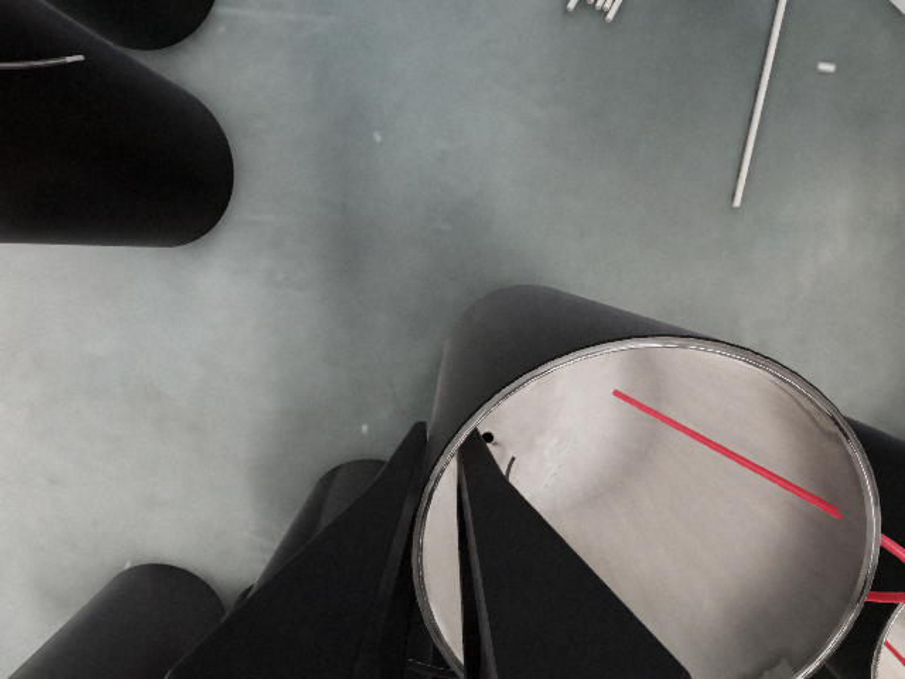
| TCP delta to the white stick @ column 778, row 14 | right 18.1 cm, then up 11.7 cm, then forward 20.6 cm |
